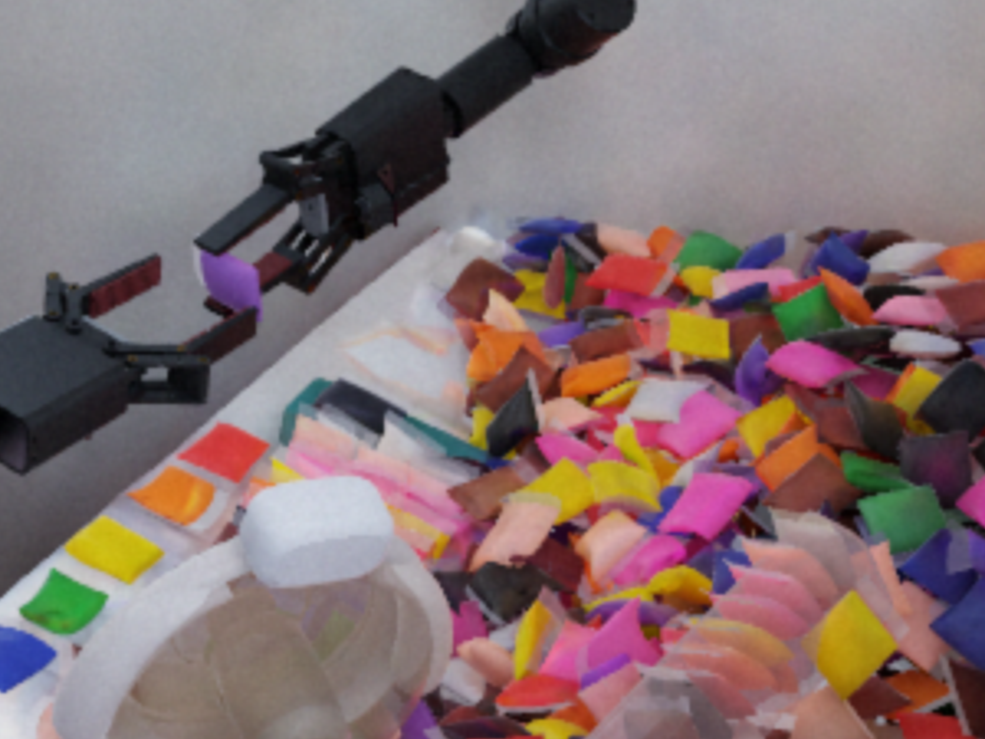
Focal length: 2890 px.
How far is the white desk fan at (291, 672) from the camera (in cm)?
190.5
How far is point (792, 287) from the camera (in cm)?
232.9
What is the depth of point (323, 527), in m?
1.767
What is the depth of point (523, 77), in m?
2.216
